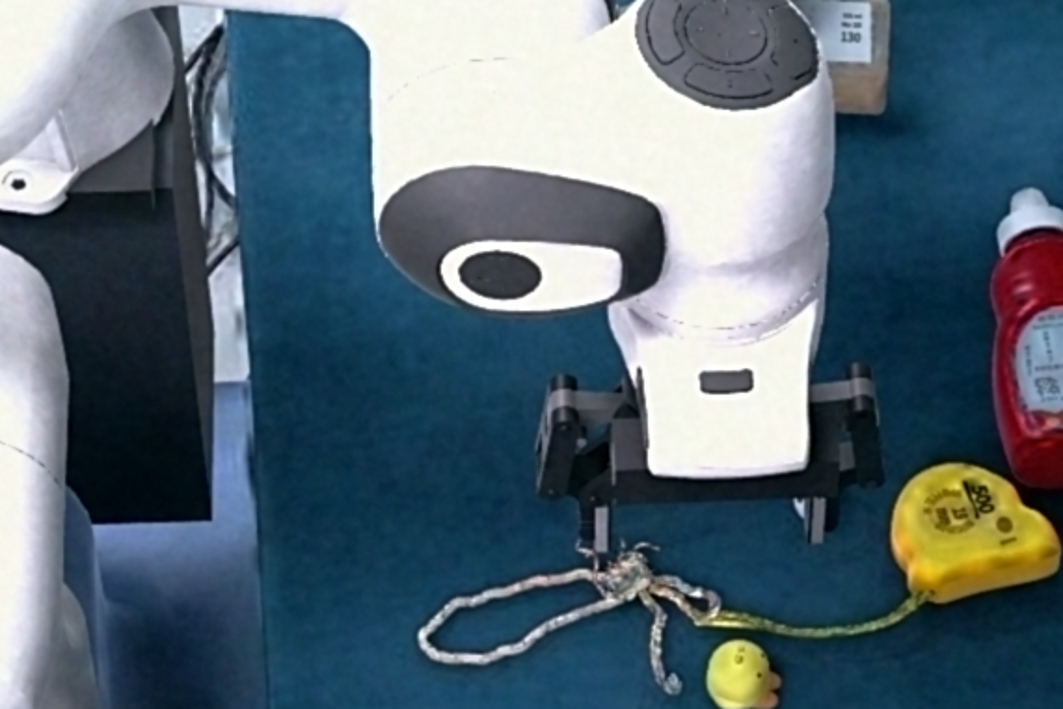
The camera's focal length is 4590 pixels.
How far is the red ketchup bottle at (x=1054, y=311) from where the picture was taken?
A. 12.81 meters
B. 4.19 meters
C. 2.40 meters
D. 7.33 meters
C.
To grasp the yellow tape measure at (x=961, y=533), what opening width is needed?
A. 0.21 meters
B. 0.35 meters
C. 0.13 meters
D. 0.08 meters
D.
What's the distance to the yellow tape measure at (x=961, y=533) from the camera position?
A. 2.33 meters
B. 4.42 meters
A.
